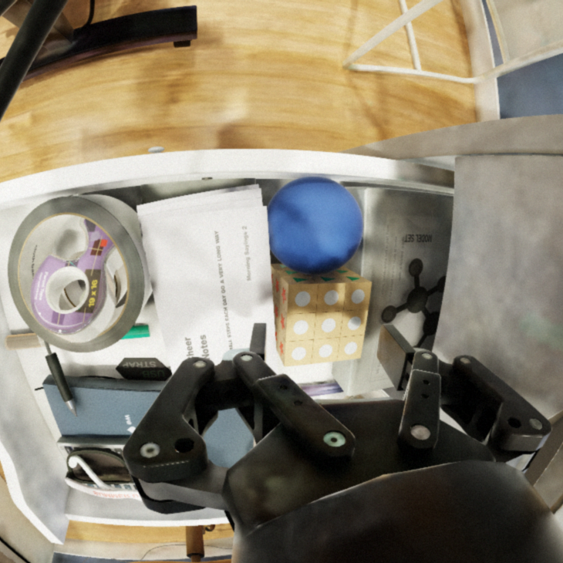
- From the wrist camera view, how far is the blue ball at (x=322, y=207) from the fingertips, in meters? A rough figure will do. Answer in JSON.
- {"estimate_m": 0.07}
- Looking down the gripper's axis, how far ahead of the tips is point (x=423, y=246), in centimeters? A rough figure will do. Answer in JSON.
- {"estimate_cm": 5}
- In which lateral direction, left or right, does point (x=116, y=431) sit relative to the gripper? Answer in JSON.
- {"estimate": "left"}
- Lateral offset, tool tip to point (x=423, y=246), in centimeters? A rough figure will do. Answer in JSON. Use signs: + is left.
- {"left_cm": -8}
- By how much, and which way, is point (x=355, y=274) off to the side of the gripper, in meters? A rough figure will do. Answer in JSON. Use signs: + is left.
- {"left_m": -0.03}
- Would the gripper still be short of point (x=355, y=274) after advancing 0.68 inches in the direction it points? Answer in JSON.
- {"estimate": true}
